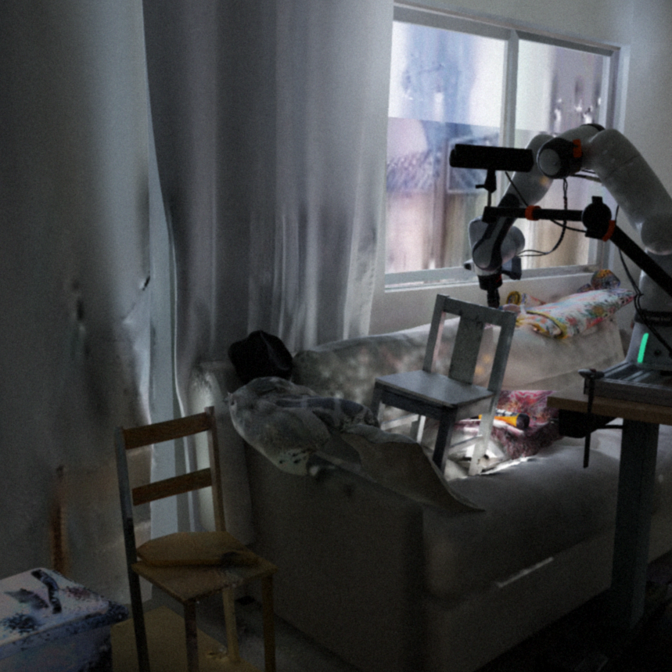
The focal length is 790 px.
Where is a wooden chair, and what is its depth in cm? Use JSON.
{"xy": [180, 562], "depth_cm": 199.5}
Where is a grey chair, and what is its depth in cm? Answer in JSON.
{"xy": [447, 391], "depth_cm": 223.6}
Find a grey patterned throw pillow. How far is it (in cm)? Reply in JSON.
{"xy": [281, 434], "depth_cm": 195.3}
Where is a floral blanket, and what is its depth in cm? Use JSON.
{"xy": [582, 312], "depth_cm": 331.1}
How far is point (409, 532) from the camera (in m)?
1.880
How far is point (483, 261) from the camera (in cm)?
231.6
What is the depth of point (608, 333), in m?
3.397
